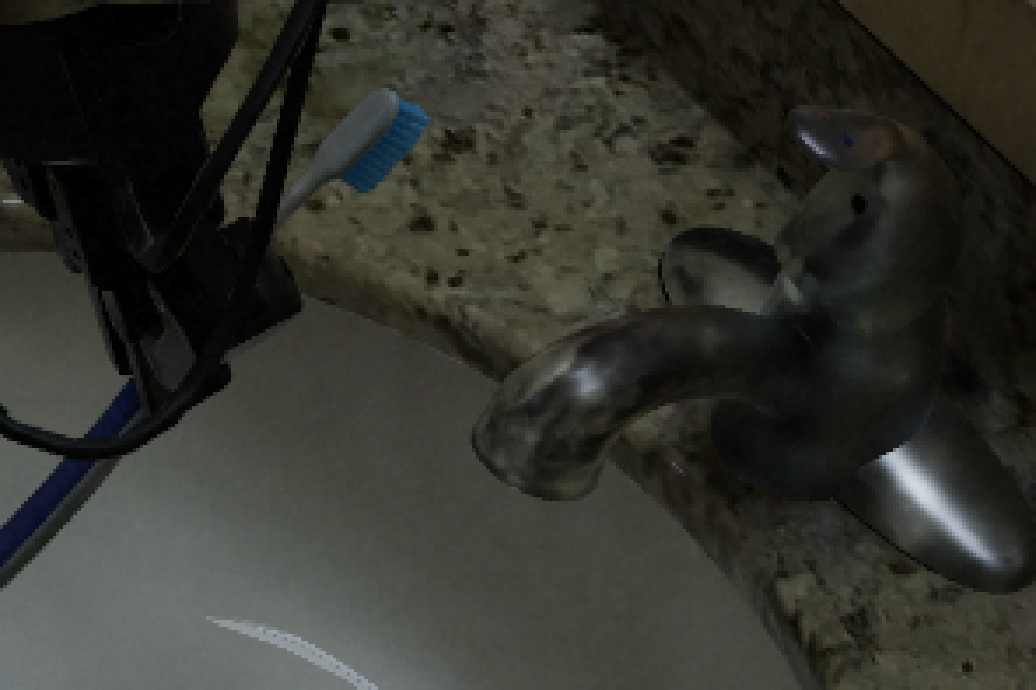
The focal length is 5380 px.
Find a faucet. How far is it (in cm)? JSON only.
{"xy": [859, 267], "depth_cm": 152.4}
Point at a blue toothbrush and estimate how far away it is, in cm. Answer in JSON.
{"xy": [19, 544], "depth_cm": 128.0}
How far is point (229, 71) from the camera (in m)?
1.677
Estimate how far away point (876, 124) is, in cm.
147.0
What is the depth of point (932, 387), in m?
1.561
